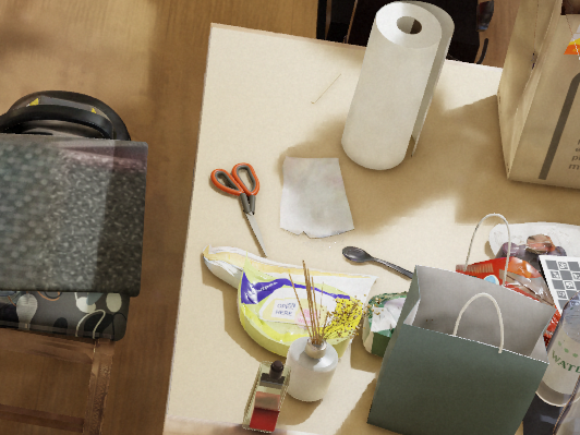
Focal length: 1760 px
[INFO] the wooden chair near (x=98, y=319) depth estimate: 3.07 m
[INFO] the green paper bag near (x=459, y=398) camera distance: 2.52 m
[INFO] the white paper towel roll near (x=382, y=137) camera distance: 2.94 m
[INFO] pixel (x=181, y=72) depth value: 4.20 m
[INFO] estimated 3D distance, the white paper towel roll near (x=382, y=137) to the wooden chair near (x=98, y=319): 0.59 m
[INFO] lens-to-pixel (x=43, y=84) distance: 4.09 m
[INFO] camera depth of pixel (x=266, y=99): 3.07 m
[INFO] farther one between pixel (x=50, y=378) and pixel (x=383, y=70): Pixel (x=50, y=378)
